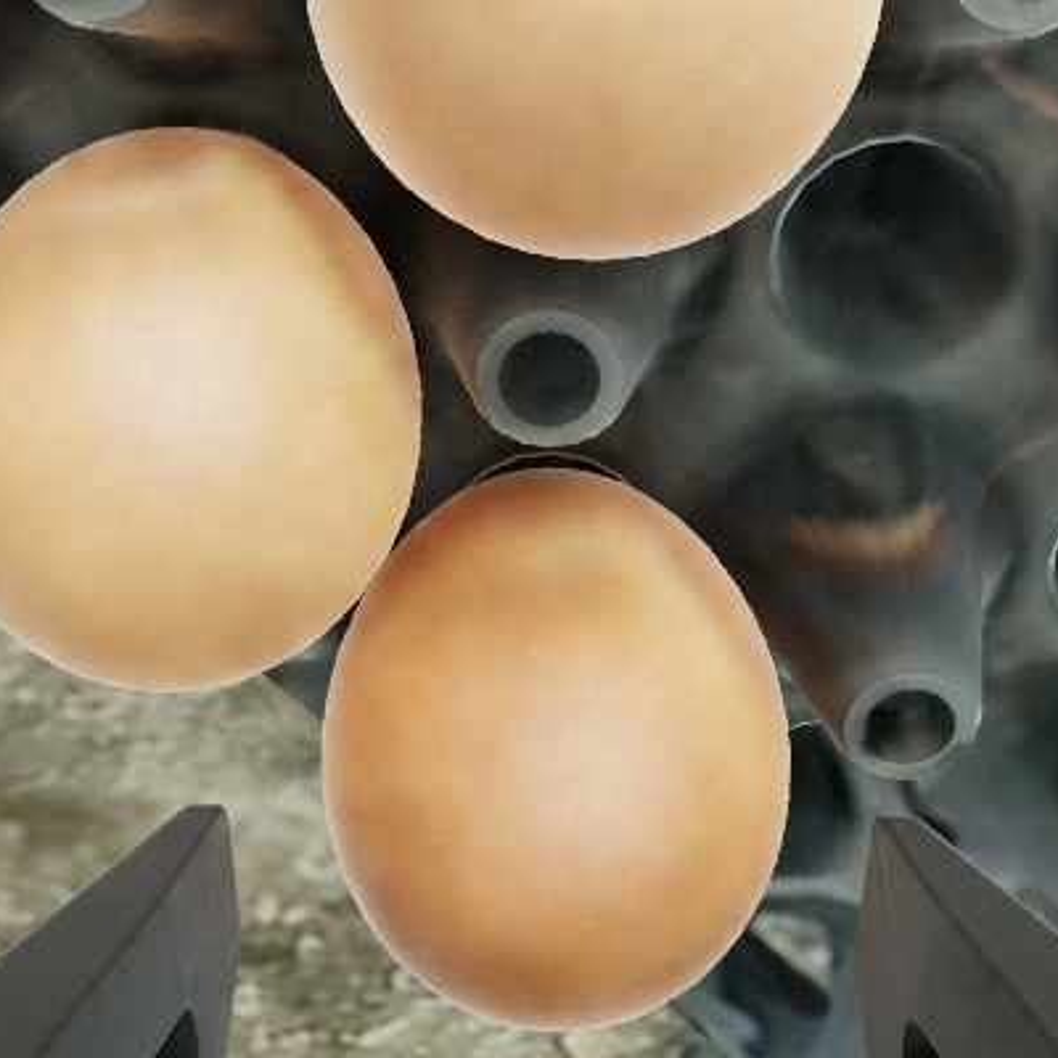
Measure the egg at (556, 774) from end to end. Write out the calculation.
Real span ≈ 4.7 cm
Endpoints: (556, 468), (556, 1030)
Span in pixels = 1030 - 468 = 562 px
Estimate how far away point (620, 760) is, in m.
0.111
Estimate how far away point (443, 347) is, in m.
0.138
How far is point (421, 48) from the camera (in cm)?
8.5
